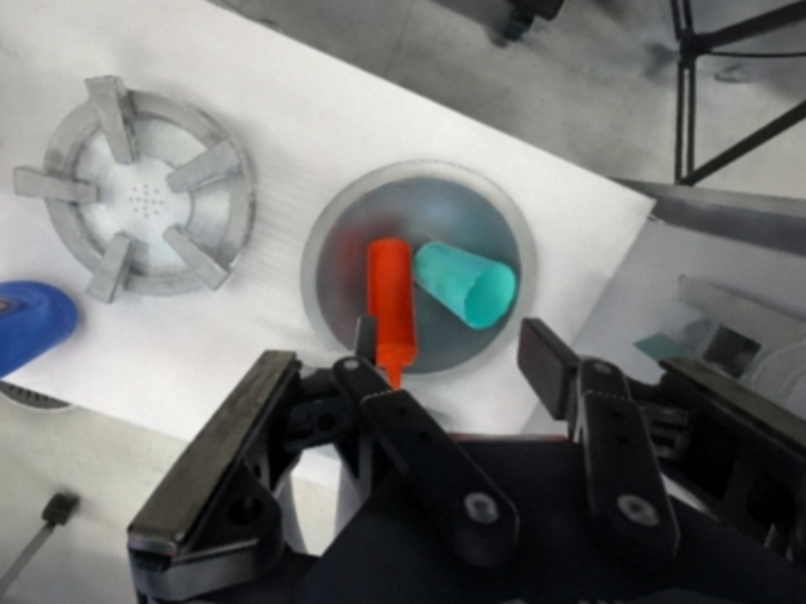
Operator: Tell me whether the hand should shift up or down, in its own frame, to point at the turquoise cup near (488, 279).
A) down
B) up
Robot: A)
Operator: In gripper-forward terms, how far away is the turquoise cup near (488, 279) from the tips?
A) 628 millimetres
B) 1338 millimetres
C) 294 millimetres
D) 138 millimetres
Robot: D)
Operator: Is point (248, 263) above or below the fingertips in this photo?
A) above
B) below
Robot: A)
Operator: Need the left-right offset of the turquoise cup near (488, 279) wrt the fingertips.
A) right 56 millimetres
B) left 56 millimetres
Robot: A)
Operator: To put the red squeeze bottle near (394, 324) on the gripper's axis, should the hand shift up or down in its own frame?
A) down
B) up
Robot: A)
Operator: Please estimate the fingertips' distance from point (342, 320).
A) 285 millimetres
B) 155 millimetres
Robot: B)
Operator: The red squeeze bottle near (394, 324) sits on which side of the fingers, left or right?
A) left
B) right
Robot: A)
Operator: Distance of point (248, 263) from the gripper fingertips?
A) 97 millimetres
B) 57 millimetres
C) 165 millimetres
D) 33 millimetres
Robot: C)
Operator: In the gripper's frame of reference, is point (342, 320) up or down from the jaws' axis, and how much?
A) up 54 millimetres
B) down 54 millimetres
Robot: B)
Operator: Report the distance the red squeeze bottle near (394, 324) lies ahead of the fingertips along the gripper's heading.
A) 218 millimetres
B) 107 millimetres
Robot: B)
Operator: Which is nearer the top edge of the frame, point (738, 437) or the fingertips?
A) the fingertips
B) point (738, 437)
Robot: A)
